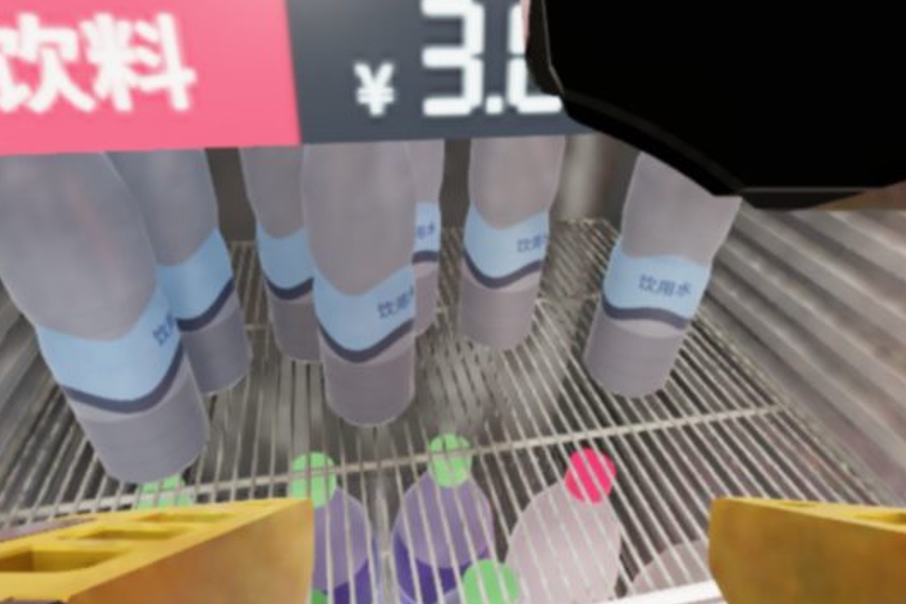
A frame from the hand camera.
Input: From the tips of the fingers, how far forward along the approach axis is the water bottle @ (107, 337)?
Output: Still 13.0 cm.
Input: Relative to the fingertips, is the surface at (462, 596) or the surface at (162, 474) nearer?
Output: closer: the surface at (462, 596)
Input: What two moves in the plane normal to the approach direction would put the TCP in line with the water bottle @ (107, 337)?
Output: Approximately 15.3 cm left and 1.1 cm up.
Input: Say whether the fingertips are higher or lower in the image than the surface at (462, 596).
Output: In the image, the fingertips appear higher than the surface at (462, 596).
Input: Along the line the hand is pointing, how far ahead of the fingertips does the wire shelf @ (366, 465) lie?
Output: About 19.7 cm.
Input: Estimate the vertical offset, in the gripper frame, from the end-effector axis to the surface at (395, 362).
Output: Move 1.6 cm down.
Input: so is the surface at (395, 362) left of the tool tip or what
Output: Yes
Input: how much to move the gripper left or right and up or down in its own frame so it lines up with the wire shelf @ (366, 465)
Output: Move 5.0 cm left and 7.7 cm down.
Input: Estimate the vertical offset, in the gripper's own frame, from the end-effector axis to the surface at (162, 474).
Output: Shift 7.1 cm down.
